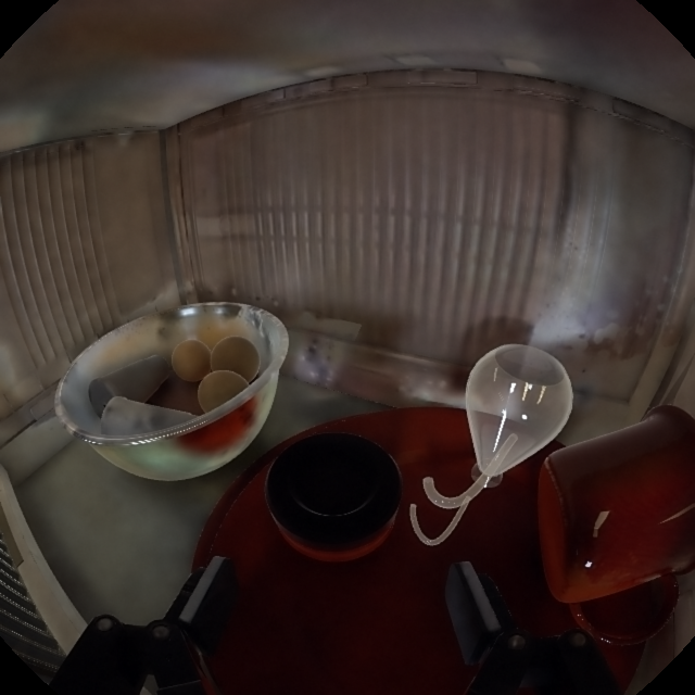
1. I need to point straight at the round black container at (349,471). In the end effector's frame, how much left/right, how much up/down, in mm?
3 mm right, 24 mm up.
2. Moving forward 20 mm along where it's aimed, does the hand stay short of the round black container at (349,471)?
Yes.
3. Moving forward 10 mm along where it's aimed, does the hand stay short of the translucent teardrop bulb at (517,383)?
Yes.
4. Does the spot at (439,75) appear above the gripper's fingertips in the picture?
Yes.
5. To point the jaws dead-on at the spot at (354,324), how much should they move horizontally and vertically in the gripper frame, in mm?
8 mm right, 97 mm up.
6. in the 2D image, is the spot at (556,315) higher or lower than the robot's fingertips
Higher.
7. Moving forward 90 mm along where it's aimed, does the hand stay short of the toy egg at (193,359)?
Yes.
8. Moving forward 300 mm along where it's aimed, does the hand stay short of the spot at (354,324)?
No.
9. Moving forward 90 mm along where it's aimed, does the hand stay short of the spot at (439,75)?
No.
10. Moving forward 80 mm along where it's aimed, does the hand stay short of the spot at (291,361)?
Yes.
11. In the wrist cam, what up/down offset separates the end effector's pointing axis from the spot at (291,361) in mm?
63 mm up.
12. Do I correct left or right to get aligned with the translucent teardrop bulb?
Right.
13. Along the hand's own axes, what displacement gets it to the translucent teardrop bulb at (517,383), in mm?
82 mm right, 70 mm up, 30 mm forward.
